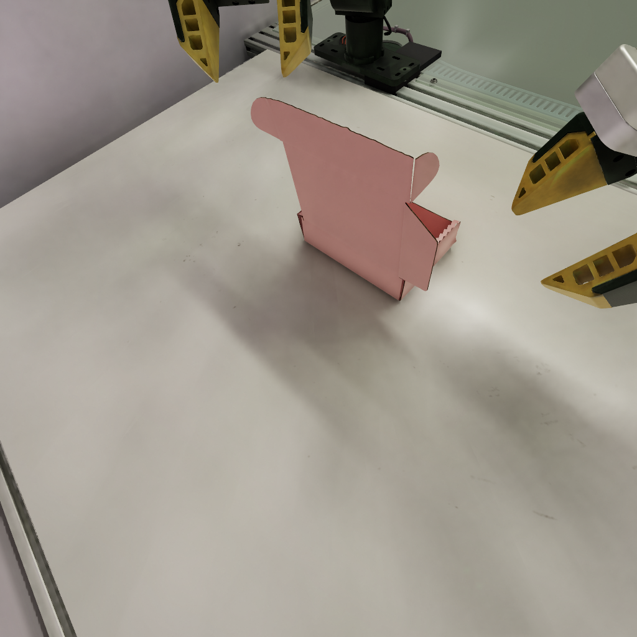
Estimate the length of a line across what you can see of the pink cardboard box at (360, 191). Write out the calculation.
Physical size ~ 23.7 cm
Endpoints: (253, 122), (449, 248)
Size in pixels = sqrt((449 - 253)**2 + (248 - 122)**2) = 233 px
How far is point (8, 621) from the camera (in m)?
0.29
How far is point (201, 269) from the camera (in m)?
0.45
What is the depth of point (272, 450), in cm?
32.5
